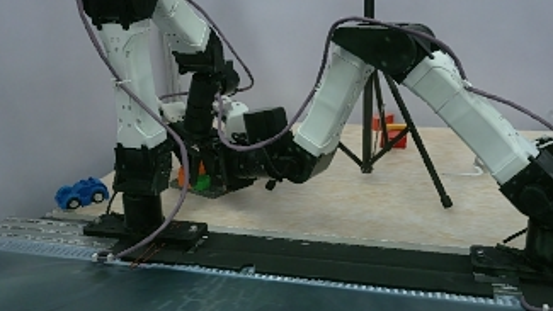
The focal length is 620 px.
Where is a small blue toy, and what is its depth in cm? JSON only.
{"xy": [97, 187], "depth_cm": 119.9}
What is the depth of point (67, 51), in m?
1.318
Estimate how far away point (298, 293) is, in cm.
84.6
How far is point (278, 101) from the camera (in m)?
1.729
